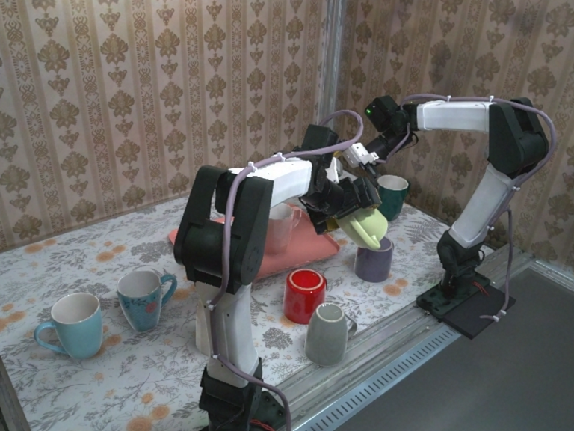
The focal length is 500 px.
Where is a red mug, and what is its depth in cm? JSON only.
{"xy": [303, 289], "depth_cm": 100.3}
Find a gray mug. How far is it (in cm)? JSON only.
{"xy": [326, 330], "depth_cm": 90.9}
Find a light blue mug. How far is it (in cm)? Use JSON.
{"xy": [77, 310], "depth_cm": 94.9}
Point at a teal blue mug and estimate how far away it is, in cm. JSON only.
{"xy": [137, 292], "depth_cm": 101.8}
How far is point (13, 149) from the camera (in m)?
1.155
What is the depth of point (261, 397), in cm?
85.4
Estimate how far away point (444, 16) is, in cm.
129.6
